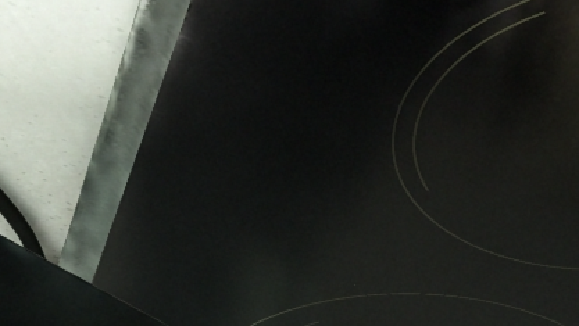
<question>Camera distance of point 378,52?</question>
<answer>~36.1 centimeters</answer>
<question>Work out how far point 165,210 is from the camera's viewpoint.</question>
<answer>~42.8 centimeters</answer>
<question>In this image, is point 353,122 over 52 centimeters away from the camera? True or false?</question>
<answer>false</answer>
